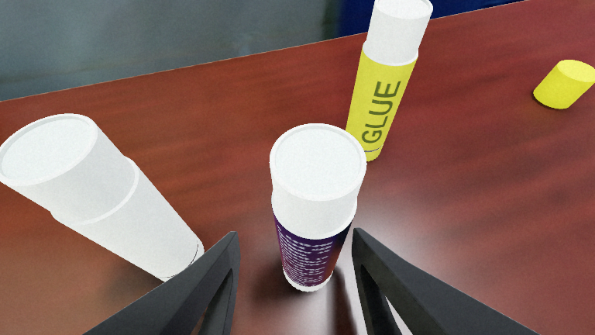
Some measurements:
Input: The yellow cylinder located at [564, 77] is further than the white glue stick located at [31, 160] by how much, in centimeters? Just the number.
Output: 12.1
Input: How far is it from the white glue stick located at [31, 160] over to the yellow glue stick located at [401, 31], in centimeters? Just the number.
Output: 12.1
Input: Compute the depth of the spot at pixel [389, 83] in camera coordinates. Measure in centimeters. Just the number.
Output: 12.1
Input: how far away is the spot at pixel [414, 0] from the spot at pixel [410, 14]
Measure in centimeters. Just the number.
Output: 1.3
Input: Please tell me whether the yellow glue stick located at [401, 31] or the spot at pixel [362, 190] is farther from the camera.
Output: spot at pixel [362, 190]
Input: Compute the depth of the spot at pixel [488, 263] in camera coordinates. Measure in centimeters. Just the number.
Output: 13.4
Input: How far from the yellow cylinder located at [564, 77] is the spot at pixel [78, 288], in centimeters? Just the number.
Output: 31.7
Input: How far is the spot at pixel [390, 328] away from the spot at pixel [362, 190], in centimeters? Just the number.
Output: 8.1
